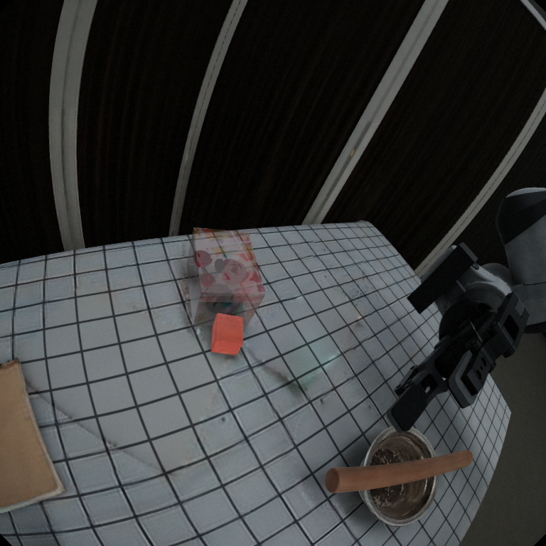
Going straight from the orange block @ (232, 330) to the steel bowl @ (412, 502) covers 12.9 in.
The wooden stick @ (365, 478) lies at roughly 7.1 in from the camera.
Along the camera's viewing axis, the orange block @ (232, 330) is 11.6 in out.
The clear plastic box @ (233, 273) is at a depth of 11.8 in.
